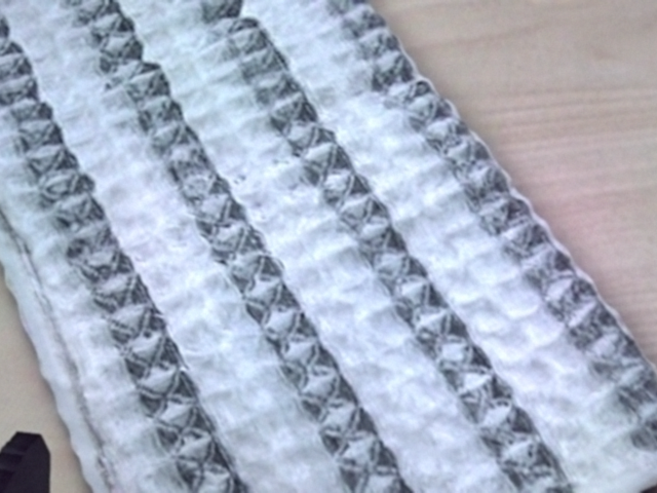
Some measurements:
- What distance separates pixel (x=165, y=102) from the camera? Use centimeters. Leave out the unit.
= 23.9
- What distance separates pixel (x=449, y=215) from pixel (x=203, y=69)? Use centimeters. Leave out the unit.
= 9.0
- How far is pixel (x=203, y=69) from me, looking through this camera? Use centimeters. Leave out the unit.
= 24.2
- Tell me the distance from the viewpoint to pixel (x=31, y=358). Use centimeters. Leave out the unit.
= 21.3
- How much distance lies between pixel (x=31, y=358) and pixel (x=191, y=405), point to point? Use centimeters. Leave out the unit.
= 4.9
